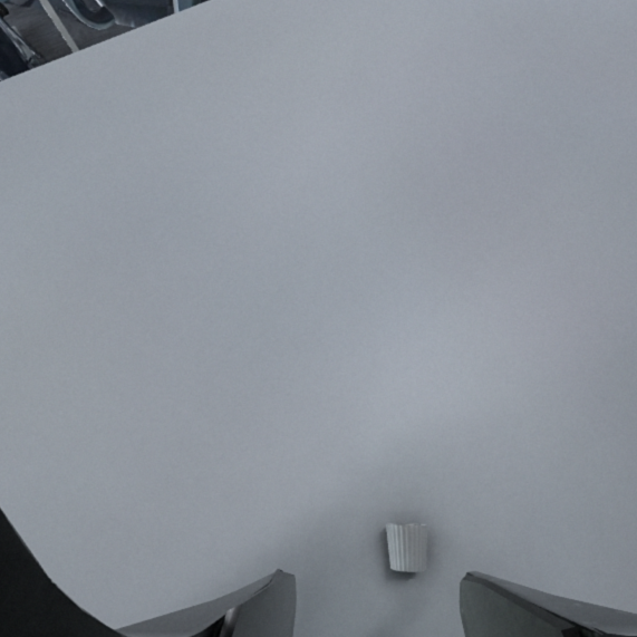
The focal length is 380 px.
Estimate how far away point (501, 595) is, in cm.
7.2
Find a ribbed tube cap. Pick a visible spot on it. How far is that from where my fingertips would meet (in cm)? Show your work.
Where the fingertips would meet: at (374, 568), depth ≈ 10.1 cm
Ribbed tube cap: at (402, 541), depth ≈ 15.0 cm
Ahead = object depth − fingertip depth = 15.0 − 10.1 = 4.9 cm
Right of the fingertips ≈ 1.3 cm
Down from the fingertips ≈ 2.4 cm
Straight-line distance = √(ahead² + right² + down²) = √(4.9² + 1.3² + 2.4²) = 5.6 cm
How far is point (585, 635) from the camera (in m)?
0.050
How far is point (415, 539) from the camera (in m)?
0.151
